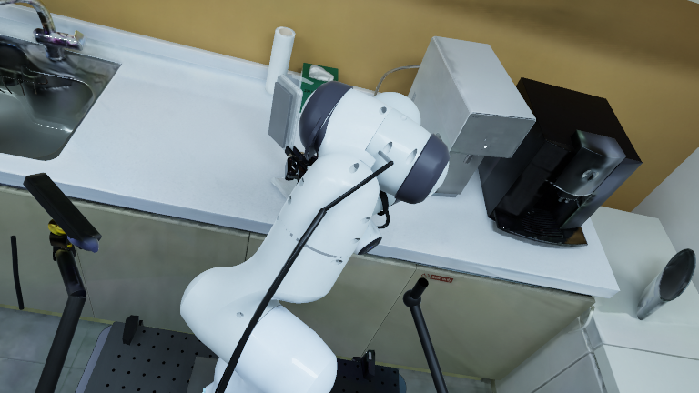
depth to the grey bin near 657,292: 1.41 meters.
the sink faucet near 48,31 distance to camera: 1.38 meters.
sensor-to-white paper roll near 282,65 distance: 1.49 meters.
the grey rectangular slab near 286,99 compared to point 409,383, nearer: The grey rectangular slab near 286,99.
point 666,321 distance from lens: 1.51 meters.
